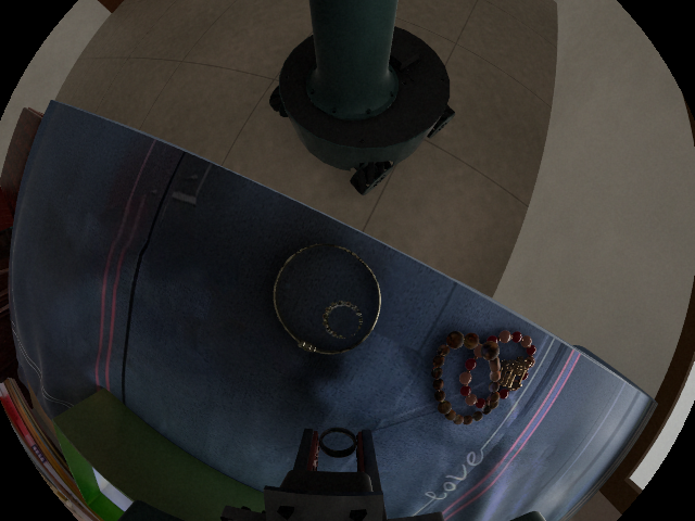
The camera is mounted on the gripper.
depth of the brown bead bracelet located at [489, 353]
approx. 126 mm

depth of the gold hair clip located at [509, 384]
approx. 126 mm

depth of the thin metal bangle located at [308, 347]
approx. 137 mm

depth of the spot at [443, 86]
approx. 580 mm

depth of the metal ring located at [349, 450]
approx. 122 mm

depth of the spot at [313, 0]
approx. 263 mm

